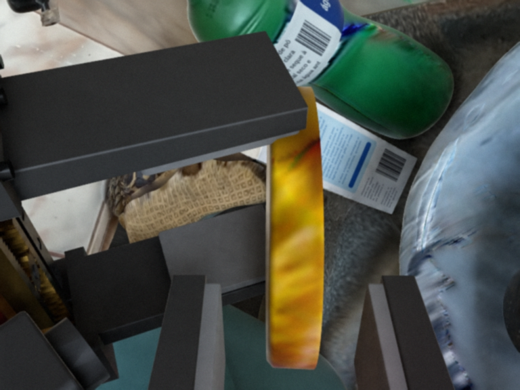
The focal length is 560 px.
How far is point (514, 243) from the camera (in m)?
0.324
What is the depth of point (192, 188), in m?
0.744
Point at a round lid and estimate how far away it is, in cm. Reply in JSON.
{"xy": [284, 318], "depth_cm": 11.7}
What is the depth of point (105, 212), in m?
0.891
